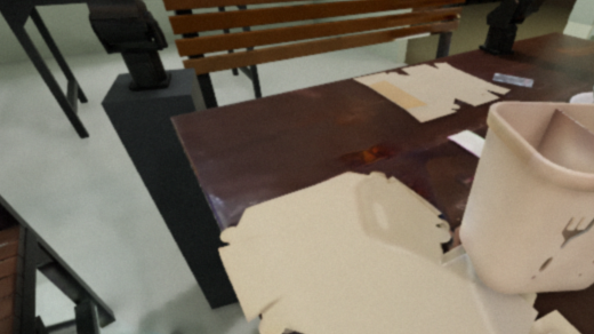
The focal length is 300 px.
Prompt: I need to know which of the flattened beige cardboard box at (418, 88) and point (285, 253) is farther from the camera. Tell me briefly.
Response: The flattened beige cardboard box at (418, 88) is farther.

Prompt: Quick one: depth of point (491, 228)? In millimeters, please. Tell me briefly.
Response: The depth is 209 mm.

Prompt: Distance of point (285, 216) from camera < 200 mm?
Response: No.

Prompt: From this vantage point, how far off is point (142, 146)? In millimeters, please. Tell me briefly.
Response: 648 mm or so.

